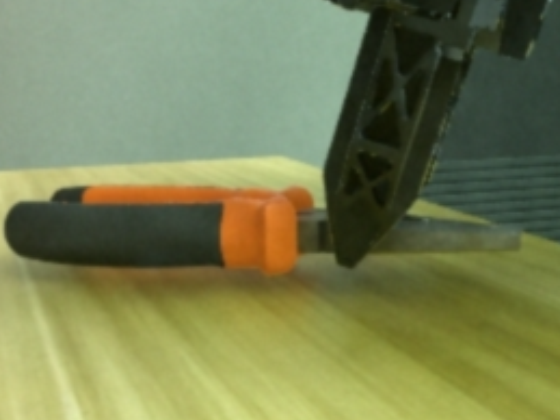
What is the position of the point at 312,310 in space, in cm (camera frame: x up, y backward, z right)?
(-2.8, -27.4, 0.9)

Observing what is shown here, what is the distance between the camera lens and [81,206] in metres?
0.312

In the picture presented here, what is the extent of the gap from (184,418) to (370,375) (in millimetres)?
47

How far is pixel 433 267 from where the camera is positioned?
326 mm

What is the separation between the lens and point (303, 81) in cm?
203.3

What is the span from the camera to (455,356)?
0.763 feet

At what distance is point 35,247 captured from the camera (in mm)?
317

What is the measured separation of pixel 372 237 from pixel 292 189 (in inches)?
1.59

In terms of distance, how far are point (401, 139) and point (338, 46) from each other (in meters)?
1.800

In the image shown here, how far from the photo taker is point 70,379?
0.717 ft

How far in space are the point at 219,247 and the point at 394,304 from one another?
0.060 meters

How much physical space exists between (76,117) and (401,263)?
1.638 m

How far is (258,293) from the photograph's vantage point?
0.966ft

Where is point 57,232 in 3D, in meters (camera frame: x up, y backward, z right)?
(-0.007, -0.312, -0.071)

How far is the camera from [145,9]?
191.1 centimetres

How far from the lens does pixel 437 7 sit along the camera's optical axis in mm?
268

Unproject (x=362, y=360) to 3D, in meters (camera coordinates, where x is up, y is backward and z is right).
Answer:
(-0.035, -0.230, 0.019)

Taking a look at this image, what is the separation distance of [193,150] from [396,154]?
67.75 inches
